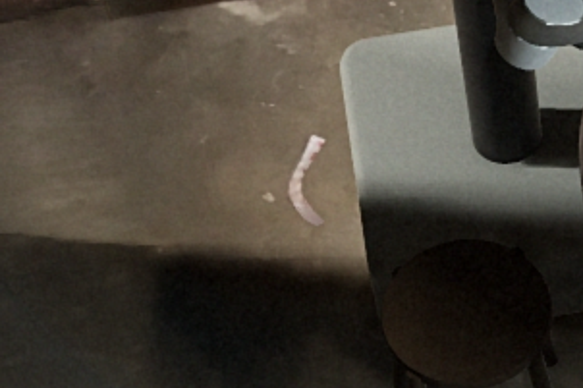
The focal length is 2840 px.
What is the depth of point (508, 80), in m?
5.025
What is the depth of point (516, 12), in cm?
404.7
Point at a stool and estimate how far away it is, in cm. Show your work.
Location: (464, 321)
Opposite edges: (394, 387), (557, 360)
Size in pixels = √((557 - 394)² + (387 - 360)²) = 165 px
True size ≈ 30.8 cm
Distance = focal length × true size / size in pixels = 2840 × 30.8 / 165 = 530.1 cm
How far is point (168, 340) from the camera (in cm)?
538.1
